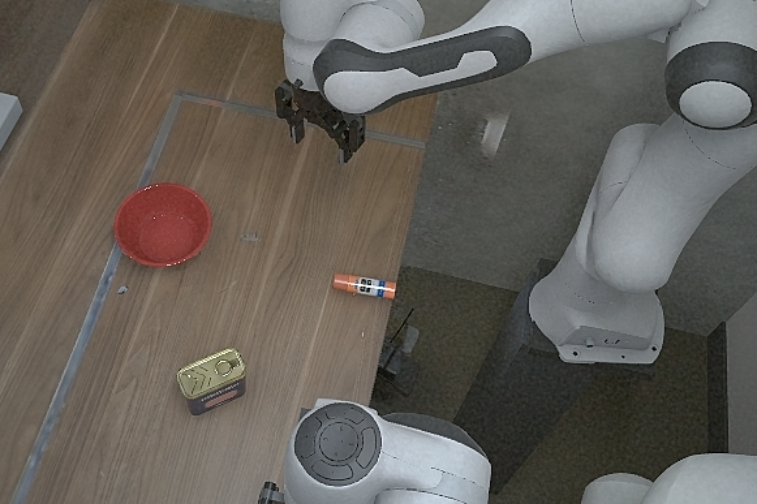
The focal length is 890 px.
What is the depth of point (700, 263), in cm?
218.6
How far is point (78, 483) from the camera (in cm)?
131.5
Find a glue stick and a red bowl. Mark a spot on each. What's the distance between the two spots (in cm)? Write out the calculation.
Glue stick: at (355, 284), depth ≈ 148.9 cm
Red bowl: at (155, 233), depth ≈ 154.6 cm
Gap in the image plane ≈ 35.3 cm
Depth gap = 154.6 - 148.9 = 5.7 cm
Total distance = sqrt(gap in the image plane^2 + depth gap^2) = sqrt(35.3^2 + 5.7^2) = 35.8 cm
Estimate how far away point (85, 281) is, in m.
1.491
